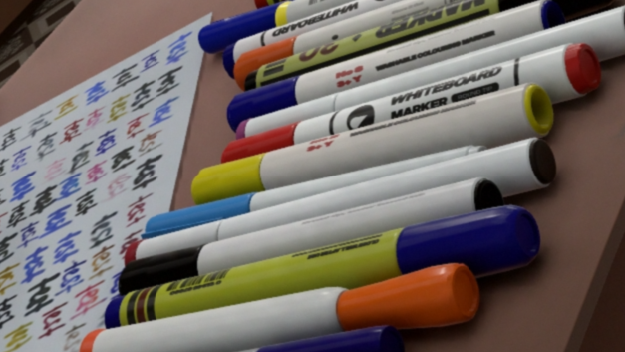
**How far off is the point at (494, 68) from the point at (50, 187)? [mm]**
240

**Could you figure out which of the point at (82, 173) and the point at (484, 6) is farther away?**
point at (82, 173)

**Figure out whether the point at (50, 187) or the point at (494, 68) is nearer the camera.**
point at (494, 68)

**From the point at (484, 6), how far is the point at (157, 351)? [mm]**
163

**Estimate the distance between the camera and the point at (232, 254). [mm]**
471

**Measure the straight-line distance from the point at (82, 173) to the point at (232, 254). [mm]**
186

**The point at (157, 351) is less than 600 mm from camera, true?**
Yes

